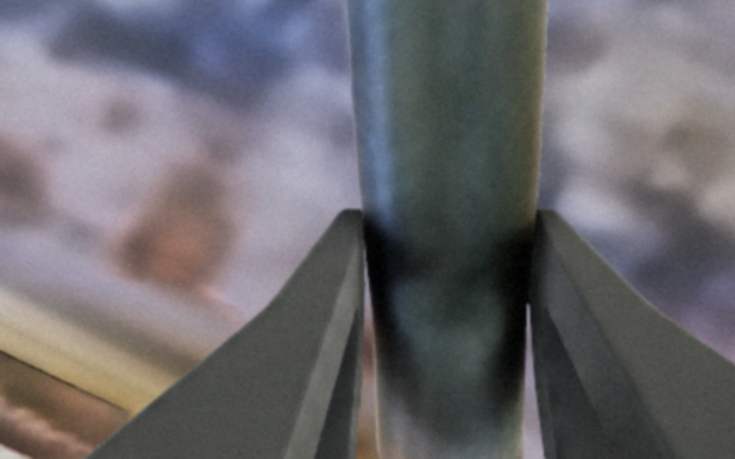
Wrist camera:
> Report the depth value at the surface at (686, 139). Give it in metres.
Approximately 0.145 metres
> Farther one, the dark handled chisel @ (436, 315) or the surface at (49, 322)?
The surface at (49, 322)
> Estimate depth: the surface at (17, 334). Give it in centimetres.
Approximately 16.2 centimetres
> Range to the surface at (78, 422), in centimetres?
Approximately 16.6 centimetres
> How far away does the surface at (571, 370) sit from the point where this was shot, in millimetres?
Approximately 112 millimetres
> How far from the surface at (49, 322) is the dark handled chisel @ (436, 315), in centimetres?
Approximately 8.3 centimetres
